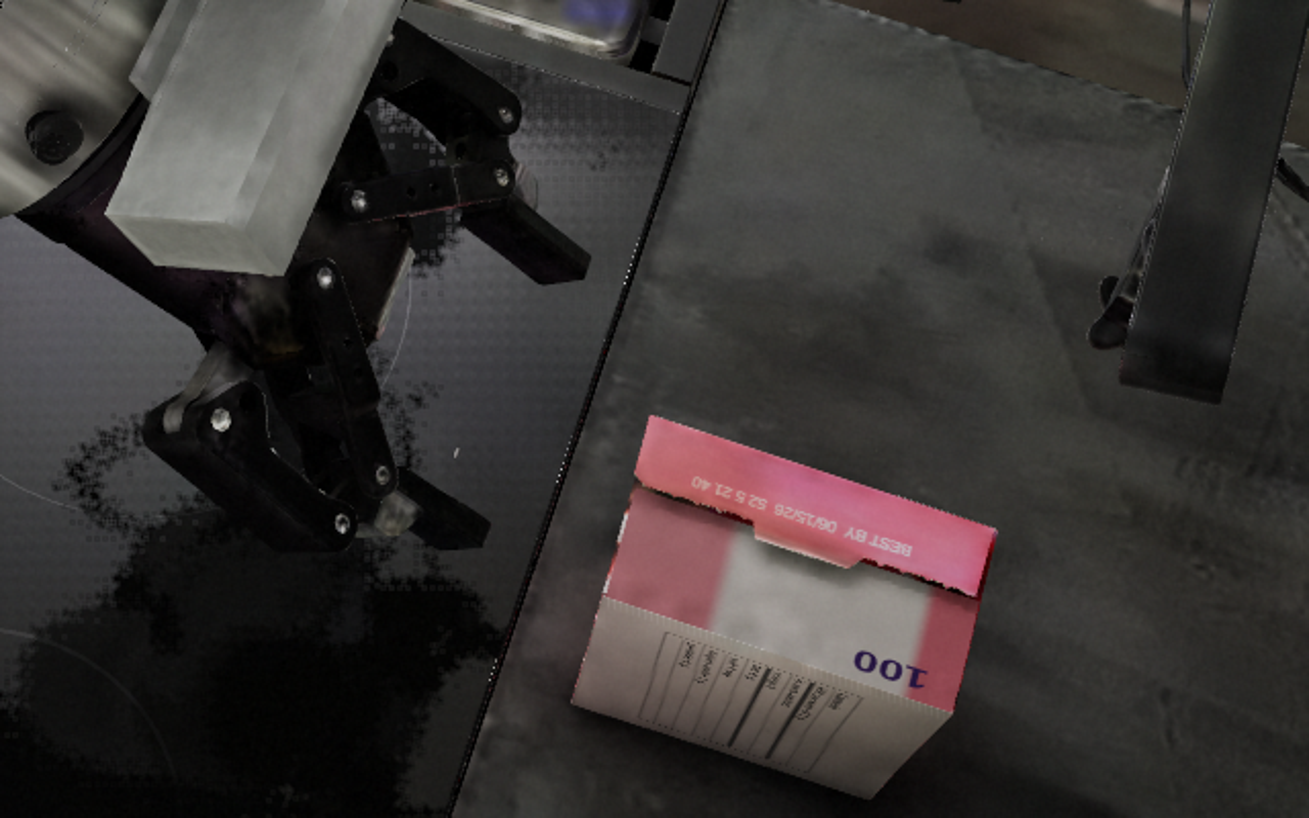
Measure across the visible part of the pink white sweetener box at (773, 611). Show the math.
True span ~ 12.1 cm
Edges: (611, 559), (963, 673)
Span in pixels = sqrt((963 - 611)**2 + (673 - 559)**2) = 370 px
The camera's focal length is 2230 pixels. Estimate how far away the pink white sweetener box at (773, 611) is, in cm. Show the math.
Depth = focal length * true span / span in pixels = 2230 * 12.1 / 370 = 72.9 cm
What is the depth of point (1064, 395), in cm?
93.6
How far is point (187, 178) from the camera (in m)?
0.495
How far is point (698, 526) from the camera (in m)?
0.739
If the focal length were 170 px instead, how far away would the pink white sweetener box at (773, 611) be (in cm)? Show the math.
Depth = focal length * true span / span in pixels = 170 * 12.1 / 370 = 5.6 cm
